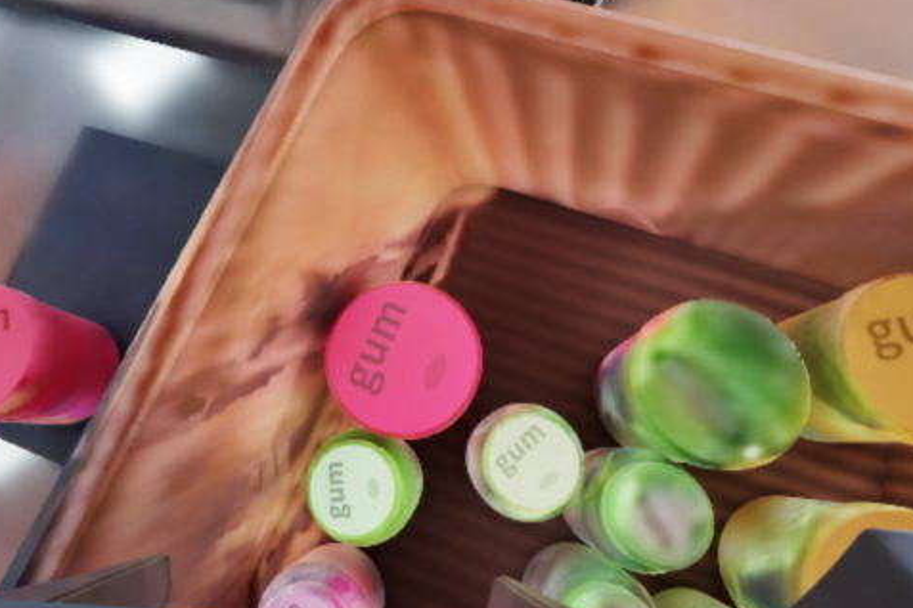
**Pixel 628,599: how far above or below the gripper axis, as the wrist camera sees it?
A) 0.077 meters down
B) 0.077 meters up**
A

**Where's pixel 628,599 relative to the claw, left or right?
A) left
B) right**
B

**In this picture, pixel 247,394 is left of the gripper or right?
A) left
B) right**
A

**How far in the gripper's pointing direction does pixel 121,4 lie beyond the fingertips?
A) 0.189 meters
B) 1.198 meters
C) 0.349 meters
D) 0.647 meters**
C

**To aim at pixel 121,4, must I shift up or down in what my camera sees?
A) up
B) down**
A

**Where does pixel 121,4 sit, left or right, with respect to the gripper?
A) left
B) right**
A

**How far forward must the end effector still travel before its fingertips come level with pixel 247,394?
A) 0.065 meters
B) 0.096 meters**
B

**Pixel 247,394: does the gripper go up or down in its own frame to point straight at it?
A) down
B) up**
A

